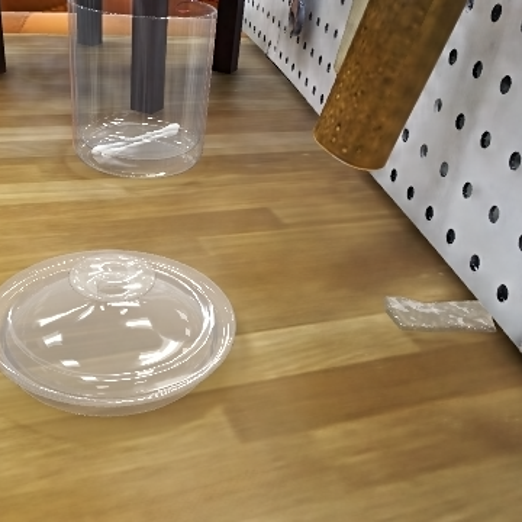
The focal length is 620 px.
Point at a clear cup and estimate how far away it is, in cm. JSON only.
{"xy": [138, 42], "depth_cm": 32.5}
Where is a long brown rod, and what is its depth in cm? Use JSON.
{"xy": [392, 61], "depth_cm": 17.9}
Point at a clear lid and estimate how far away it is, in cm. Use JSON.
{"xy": [116, 325], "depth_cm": 21.8}
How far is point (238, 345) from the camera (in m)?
0.24
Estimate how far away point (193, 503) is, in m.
0.18
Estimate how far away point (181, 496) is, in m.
0.18
